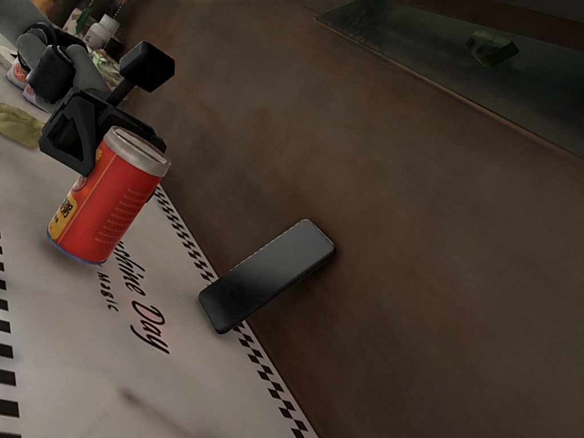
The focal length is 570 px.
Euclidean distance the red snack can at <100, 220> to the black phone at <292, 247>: 0.228 m
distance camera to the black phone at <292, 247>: 0.664 m
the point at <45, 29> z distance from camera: 0.665 m
